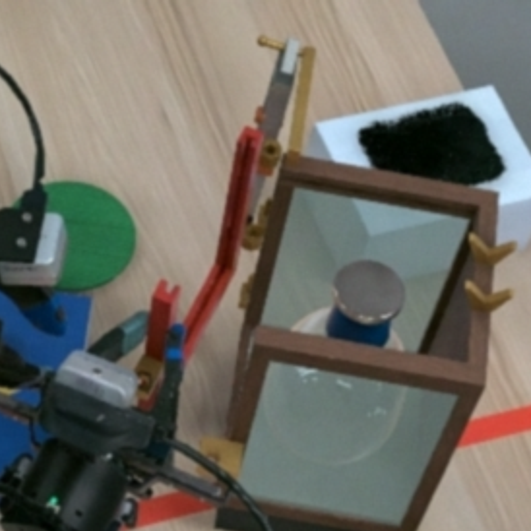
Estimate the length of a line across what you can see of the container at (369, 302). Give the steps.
Real size ≈ 4.5 cm
Edges: (331, 295), (401, 308)
Size in pixels = sqrt((401 - 331)^2 + (308 - 295)^2) = 71 px
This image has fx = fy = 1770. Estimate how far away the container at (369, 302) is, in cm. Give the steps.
Distance = focal length * real size / size in pixels = 1770 * 4.5 / 71 = 112.2 cm
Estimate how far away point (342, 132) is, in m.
1.366
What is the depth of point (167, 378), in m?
1.039
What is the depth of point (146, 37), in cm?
150.2
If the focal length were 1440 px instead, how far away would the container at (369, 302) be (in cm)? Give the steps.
Distance = focal length * real size / size in pixels = 1440 * 4.5 / 71 = 91.3 cm
